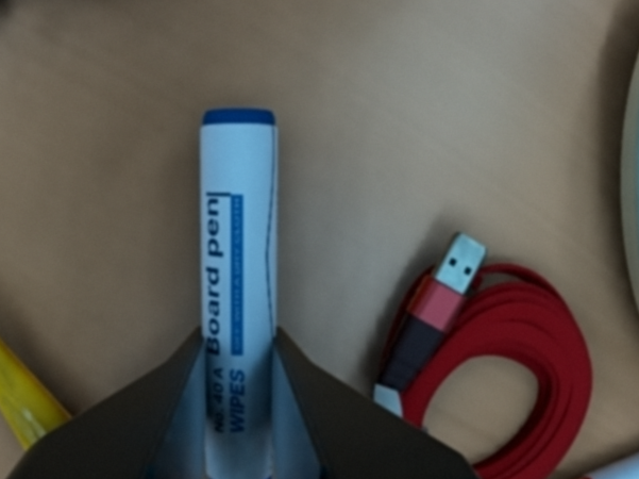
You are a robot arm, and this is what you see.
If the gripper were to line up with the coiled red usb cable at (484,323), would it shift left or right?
right
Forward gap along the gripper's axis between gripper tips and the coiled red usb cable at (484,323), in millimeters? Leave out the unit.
7
